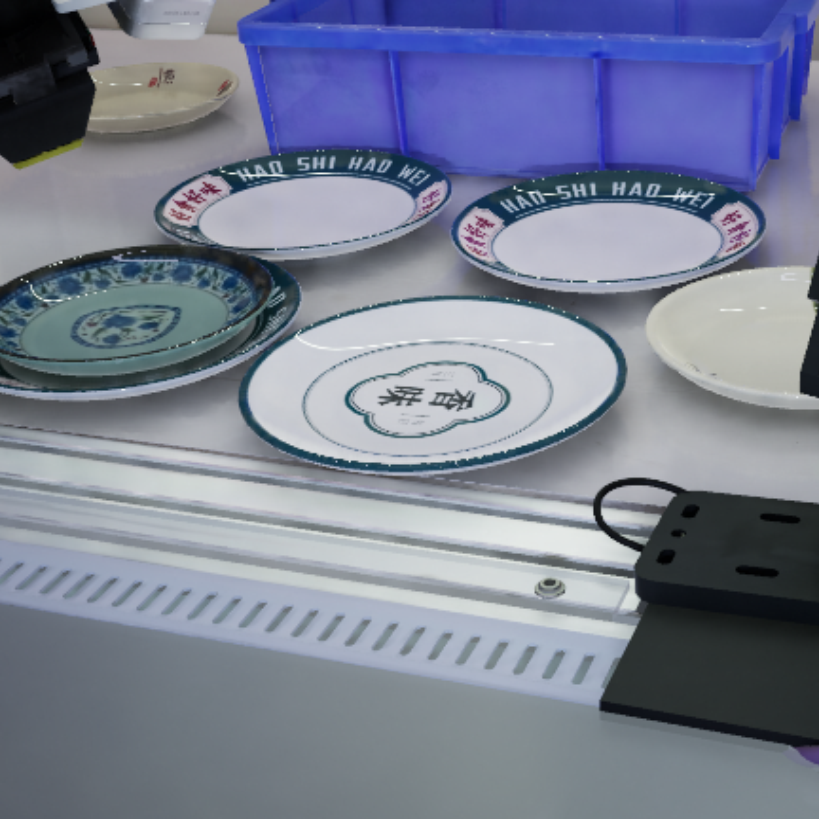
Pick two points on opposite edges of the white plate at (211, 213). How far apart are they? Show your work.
Actual size: about 18.0 cm
Edges: (153, 219), (452, 190)
Size in pixels = sqrt((452 - 153)^2 + (219 - 190)^2) = 300 px
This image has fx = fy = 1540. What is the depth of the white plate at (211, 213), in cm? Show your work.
Distance from the camera = focal length * actual size / size in pixels = 1540 * 18.0 / 300 = 92.4 cm
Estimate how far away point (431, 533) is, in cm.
63.8
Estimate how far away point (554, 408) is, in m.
0.715
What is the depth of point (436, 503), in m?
0.670
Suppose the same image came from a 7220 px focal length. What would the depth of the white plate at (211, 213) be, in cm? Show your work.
Distance from the camera = focal length * actual size / size in pixels = 7220 * 18.0 / 300 = 433.2 cm
